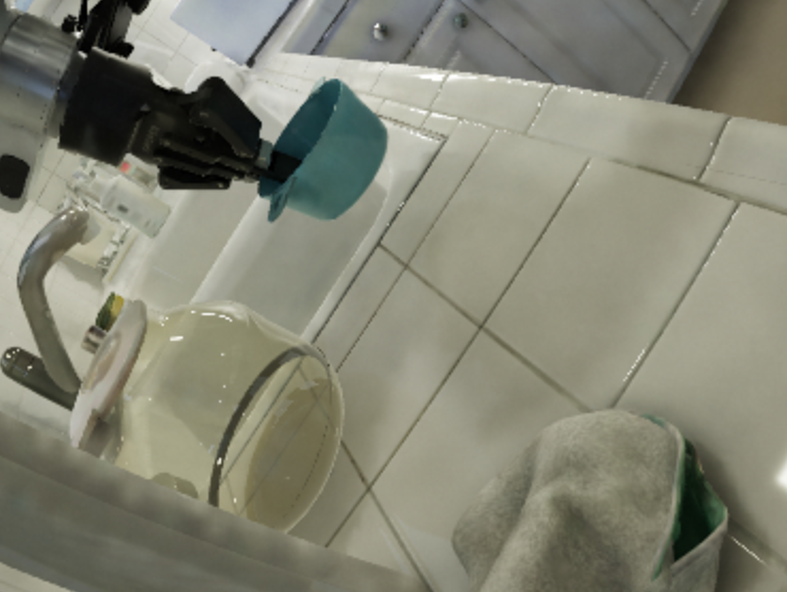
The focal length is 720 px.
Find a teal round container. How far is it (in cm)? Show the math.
Pixel: (324, 137)
Endpoints: (291, 210), (363, 102)
Size in the image = √((363 - 291)² + (210 - 102)²) = 130 px
True size ≈ 8.6 cm
Distance from the camera = focal length × true size / size in the image = 720 × 8.6 / 130 = 47.6 cm
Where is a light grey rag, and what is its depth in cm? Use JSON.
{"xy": [541, 541], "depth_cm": 22.3}
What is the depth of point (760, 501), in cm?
20.4
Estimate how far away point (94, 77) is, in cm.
43.4
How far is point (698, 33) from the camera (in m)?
1.62
